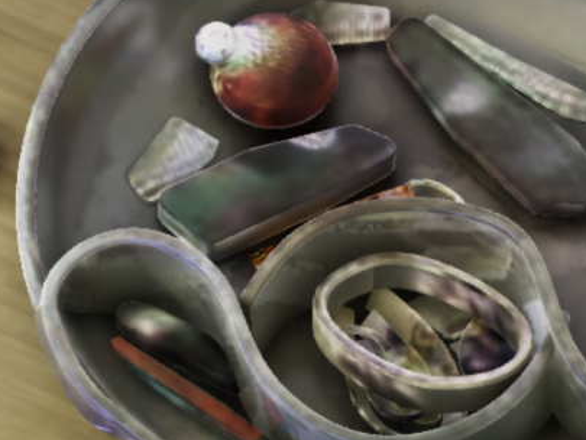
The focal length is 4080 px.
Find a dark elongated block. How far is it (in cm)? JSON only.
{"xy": [242, 196], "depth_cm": 145.0}
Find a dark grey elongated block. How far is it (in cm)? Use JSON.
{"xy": [569, 177], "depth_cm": 145.9}
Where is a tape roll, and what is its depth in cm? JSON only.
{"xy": [504, 310], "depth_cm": 140.9}
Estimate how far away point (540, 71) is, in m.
1.497
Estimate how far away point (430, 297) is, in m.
1.443
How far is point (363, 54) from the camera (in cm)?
150.6
